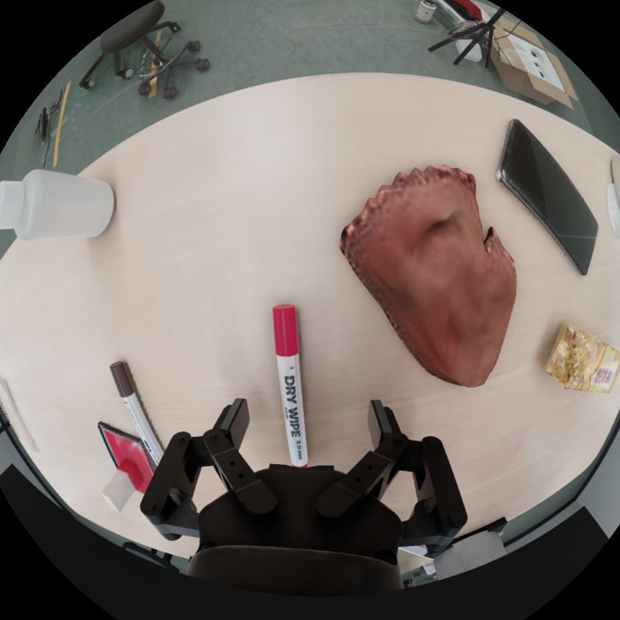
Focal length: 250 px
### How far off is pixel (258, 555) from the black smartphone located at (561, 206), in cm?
30.9 cm

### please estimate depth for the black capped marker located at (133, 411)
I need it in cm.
18.6 cm

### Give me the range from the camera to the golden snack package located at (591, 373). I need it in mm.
133 mm

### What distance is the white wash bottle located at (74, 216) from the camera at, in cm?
11.5 cm

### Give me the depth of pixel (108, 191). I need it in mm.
146 mm

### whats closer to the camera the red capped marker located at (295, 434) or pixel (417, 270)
pixel (417, 270)

